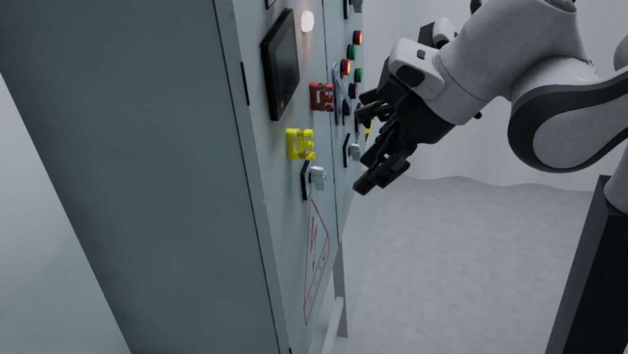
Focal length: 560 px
Question: Under 200 inches from the camera, the point at <547, 230>?
Answer: yes

Question: What's the depth to the point at <432, 92>?
Answer: about 26.3 inches

Question: I'd like to know the distance between the point at <549, 284> and the point at <230, 286>.
Answer: about 73.4 inches

Question: How far does the camera sit from the point at <291, 166>?
Answer: about 30.2 inches

Question: From the camera's point of view, is the point at <549, 284> or the point at <230, 286> farther away?
Answer: the point at <549, 284>

Question: How far does the camera sit from the point at <295, 353>?
Answer: about 35.1 inches

Question: Estimate the true distance between the point at <603, 331> and the point at <295, 353>.
Answer: about 36.8 inches

Question: Give me the range from the camera to the point at <603, 331>.
Answer: about 56.1 inches

